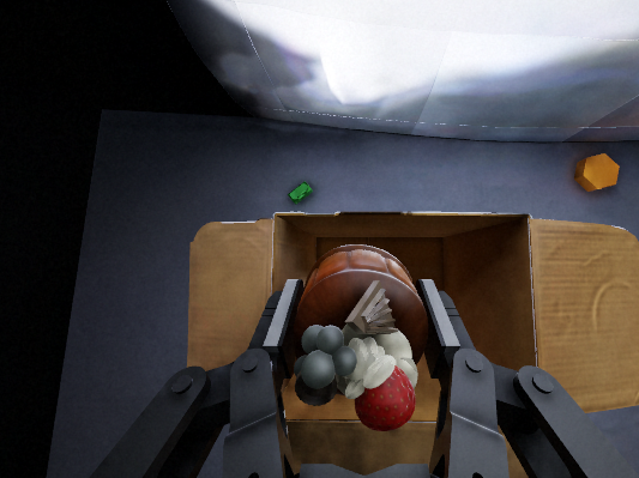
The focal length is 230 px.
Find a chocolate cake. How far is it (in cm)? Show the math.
Location: (345, 330)
Edge pixels: (293, 323), (425, 347)
Apparent span = √((425 − 293)² + (347 − 323)²) = 134 px
Physical span ≈ 5.2 cm
Distance = focal length × physical span / apparent span = 230 × 5.2 / 134 = 8.9 cm
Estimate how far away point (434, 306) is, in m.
0.098
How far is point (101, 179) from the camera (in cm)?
34.1
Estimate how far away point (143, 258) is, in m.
0.331
